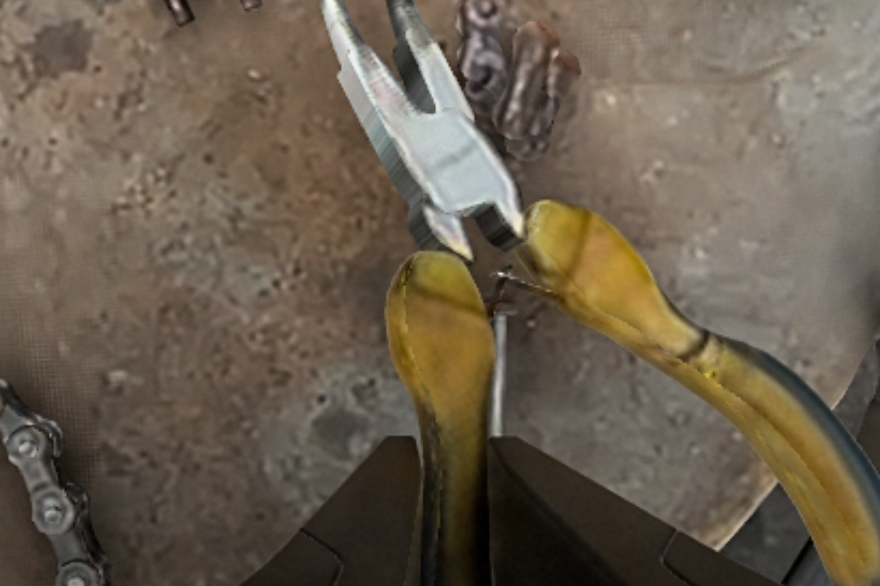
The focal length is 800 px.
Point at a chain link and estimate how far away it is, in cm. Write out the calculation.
Location: (541, 37)
Opposite edges: (509, 139), (542, 19)
Span in pixels = sqrt((542 - 509)**2 + (139 - 19)**2) = 124 px
Physical span ~ 2.2 cm
Distance from the camera = focal length * physical span / span in pixels = 800 * 2.2 / 124 = 14.2 cm
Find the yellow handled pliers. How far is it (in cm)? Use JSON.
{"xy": [464, 172], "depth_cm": 11.1}
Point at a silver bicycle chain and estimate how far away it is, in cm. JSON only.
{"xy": [39, 460], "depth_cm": 14.6}
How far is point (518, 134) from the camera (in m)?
0.14
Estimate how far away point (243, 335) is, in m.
0.15
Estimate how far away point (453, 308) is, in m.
0.10
